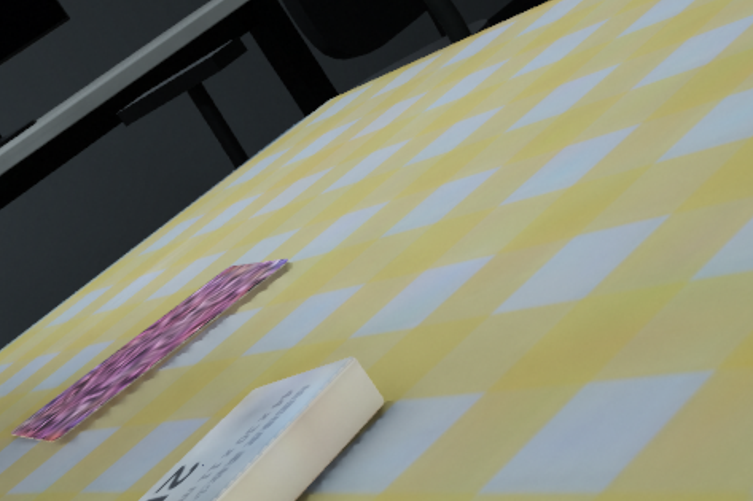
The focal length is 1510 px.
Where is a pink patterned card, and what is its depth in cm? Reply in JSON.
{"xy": [99, 393], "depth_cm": 43.5}
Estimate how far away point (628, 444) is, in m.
0.205
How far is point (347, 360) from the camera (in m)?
0.275
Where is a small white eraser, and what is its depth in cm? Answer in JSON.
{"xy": [311, 406], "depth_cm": 26.7}
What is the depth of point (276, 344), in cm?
37.1
